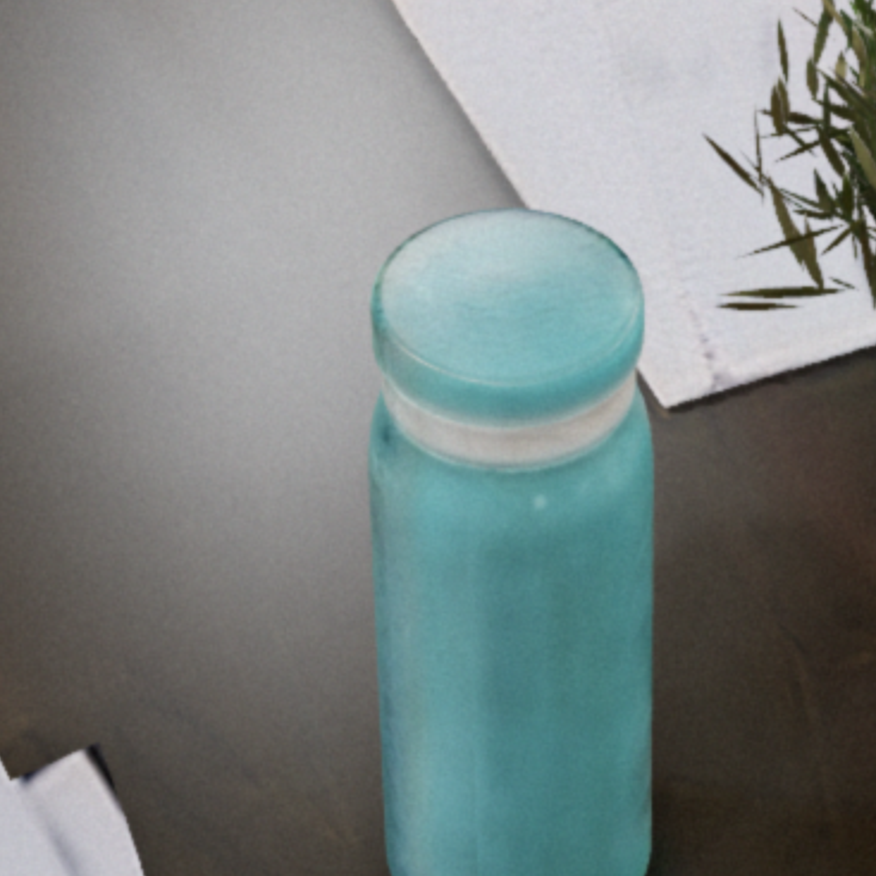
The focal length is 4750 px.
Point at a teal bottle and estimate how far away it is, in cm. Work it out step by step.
Position in the image: (511, 717)
Edge pixels: (377, 662), (651, 657)
Size in the image = sqrt((651 - 377)^2 + (662 - 657)^2) = 274 px
Actual size ≈ 6.8 cm
Distance from the camera = focal length * actual size / size in the image = 4750 * 6.8 / 274 = 117.9 cm
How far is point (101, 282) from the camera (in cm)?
141.8
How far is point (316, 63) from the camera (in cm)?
149.6
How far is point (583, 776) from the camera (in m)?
1.189
